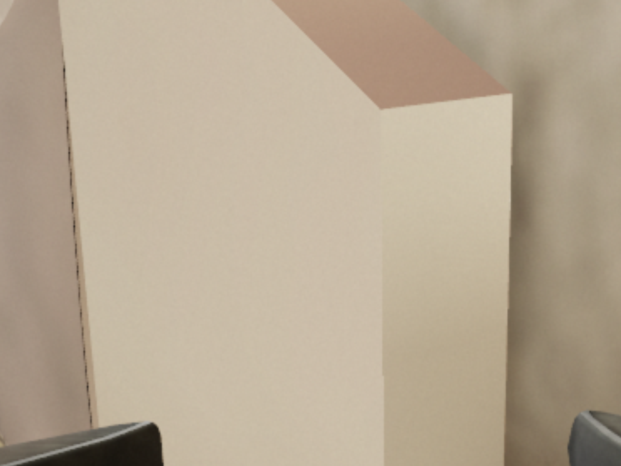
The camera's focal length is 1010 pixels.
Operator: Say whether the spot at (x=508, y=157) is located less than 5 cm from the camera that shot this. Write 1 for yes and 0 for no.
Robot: 0
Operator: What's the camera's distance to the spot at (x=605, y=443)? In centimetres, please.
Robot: 8.3
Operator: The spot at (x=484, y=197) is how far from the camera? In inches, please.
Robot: 4.3
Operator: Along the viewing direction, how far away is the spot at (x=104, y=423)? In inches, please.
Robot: 8.3
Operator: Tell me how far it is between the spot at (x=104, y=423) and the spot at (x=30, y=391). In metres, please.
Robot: 0.116
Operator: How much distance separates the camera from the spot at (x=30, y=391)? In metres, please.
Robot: 0.319
